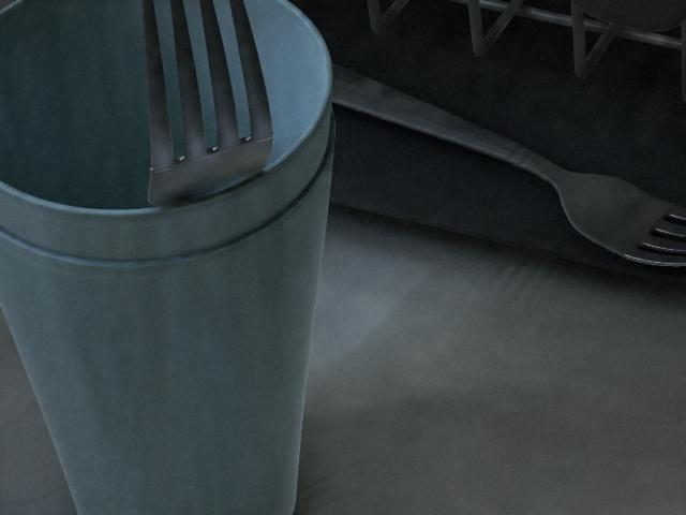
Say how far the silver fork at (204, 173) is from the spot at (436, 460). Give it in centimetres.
17.0 centimetres
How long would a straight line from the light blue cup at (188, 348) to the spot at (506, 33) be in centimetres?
23.7 centimetres
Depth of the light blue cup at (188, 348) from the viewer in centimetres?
59.1 centimetres
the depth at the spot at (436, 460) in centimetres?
69.5 centimetres
